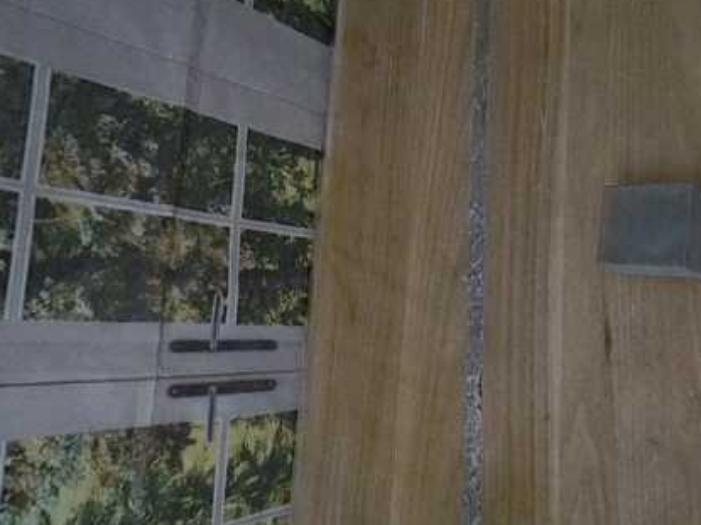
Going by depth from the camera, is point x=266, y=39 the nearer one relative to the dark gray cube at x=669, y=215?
No
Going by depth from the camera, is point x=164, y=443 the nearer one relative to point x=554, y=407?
No
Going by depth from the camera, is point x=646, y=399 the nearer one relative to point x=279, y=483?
Yes
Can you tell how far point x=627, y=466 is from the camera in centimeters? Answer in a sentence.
I'd say 35.3 cm.
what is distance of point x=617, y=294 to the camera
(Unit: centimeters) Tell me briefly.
37.5 cm from the camera.
